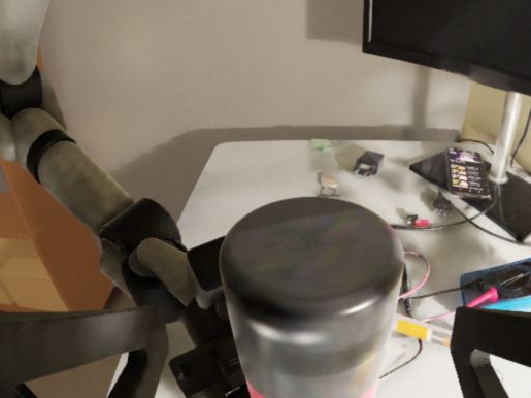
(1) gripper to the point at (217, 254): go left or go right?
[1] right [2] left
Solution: 2
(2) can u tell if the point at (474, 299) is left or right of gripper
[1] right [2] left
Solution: 1
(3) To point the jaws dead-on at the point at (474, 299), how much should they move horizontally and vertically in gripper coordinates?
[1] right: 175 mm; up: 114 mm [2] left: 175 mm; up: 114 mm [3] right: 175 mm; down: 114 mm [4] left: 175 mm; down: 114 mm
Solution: 3
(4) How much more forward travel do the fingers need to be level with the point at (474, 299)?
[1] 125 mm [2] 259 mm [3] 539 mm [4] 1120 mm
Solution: 2
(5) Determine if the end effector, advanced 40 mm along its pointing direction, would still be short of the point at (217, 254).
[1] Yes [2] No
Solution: 1
